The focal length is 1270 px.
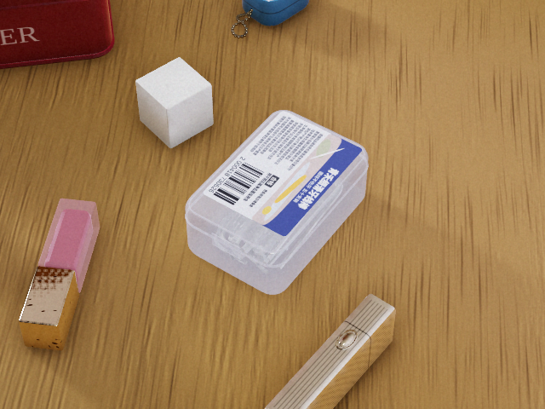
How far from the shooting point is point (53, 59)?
2.495ft

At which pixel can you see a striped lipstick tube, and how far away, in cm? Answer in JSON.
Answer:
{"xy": [329, 359], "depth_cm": 58.8}

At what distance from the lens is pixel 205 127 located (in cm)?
72.4

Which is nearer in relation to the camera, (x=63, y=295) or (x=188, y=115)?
(x=63, y=295)

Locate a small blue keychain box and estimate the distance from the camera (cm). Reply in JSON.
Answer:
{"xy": [265, 14], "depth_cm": 77.5}

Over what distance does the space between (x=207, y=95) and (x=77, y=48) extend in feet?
0.328

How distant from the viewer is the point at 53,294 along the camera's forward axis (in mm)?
622

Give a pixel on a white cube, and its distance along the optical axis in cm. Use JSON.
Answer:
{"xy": [169, 98], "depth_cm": 69.7}

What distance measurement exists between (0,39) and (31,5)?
0.102ft

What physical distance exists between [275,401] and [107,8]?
28.9 cm

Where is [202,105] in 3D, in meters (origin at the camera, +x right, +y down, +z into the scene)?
(-0.039, -0.055, 0.710)

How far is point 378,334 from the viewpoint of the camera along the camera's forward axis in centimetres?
60.3

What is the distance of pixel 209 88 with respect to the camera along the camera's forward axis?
2.311 feet

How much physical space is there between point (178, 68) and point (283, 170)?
0.100 m

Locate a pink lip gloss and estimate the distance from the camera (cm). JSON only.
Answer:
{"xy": [66, 259], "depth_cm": 63.6}

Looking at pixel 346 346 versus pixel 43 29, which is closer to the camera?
pixel 346 346

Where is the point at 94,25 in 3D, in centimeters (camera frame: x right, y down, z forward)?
(-10.4, -10.5, 74.8)

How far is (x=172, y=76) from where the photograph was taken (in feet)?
2.326

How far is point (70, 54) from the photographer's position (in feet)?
2.495

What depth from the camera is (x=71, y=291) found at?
2.067 feet

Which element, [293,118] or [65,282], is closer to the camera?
[65,282]
